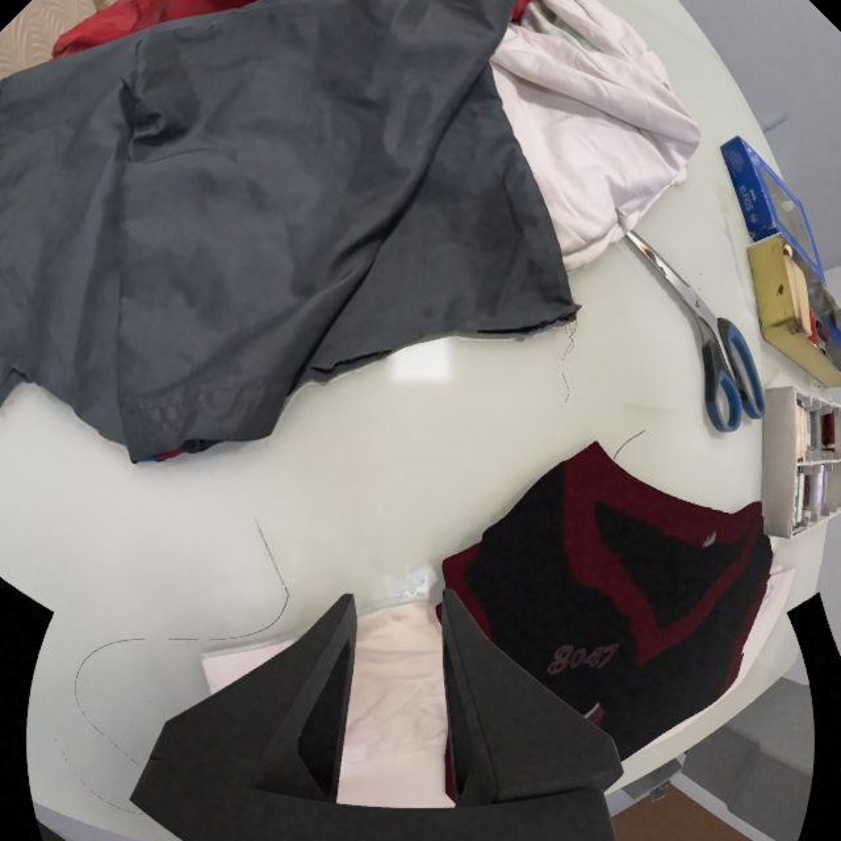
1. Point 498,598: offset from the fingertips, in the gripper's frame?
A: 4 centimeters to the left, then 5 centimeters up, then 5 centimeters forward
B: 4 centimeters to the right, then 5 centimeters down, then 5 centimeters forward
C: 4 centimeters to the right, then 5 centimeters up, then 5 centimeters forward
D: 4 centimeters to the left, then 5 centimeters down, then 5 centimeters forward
B
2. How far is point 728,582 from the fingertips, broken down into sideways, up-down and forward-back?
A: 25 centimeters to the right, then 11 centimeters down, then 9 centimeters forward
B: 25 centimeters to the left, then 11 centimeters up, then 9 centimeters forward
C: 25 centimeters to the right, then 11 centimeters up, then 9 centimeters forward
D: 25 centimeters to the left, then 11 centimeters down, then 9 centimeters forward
A
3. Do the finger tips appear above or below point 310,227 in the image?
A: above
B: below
B
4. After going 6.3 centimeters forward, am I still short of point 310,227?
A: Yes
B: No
A
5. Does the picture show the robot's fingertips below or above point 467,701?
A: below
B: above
B
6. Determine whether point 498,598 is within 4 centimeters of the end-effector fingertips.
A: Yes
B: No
B
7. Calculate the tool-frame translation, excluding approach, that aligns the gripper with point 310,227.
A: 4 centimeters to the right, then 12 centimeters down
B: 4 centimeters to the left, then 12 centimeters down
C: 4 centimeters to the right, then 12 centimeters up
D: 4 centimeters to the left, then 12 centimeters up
D
